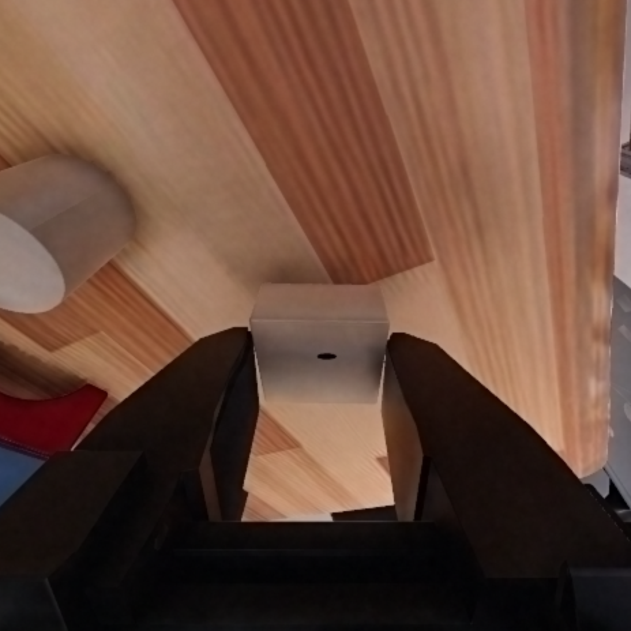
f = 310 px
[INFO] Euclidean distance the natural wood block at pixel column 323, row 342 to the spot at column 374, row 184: 0.04 m
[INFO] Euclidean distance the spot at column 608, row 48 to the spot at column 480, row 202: 0.04 m
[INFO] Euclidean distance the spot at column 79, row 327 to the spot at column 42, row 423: 0.04 m
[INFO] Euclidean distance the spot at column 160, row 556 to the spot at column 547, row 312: 0.12 m
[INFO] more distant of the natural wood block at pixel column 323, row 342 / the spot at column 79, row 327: the spot at column 79, row 327
